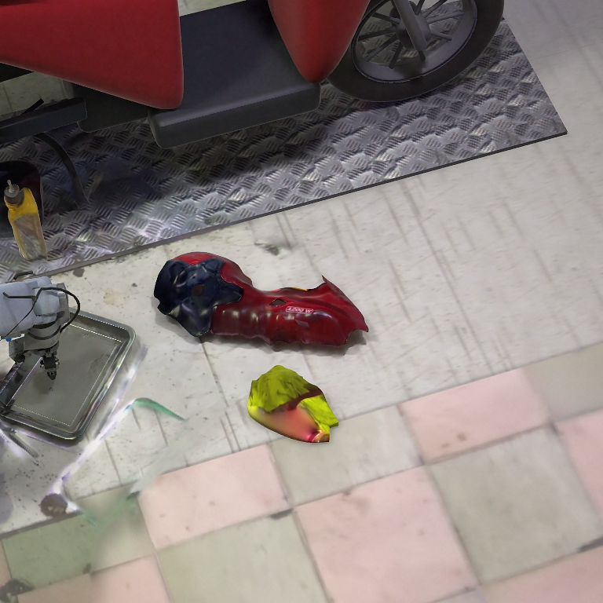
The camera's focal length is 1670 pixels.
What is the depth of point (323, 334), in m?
3.735
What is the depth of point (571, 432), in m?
3.663
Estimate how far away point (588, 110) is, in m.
4.194
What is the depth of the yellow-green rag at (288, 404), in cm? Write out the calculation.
Physical size ≈ 19.9 cm
Opposite edges: (251, 383), (329, 427)
Size in the image = sqrt((329 - 251)^2 + (427 - 383)^2) = 90 px
Depth = focal length * physical size / size in the image = 1670 * 19.9 / 90 = 369.3 cm
